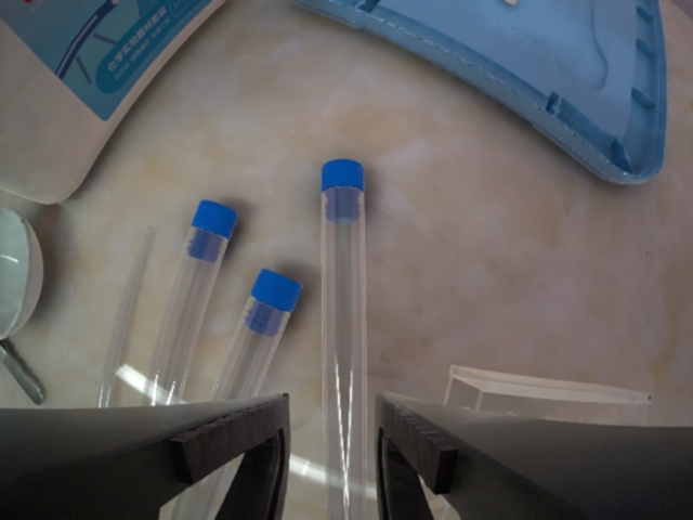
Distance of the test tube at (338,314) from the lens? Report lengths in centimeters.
10.5 cm
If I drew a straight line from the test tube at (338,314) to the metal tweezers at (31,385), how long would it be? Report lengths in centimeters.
16.1 cm
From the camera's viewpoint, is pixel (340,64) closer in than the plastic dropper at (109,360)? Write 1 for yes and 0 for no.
0
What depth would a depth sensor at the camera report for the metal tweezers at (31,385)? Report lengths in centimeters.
10.8 cm
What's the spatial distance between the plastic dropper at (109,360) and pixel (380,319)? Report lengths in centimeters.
11.0 cm
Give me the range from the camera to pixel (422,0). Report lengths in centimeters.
14.0 cm
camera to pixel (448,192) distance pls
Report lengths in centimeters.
12.9 cm
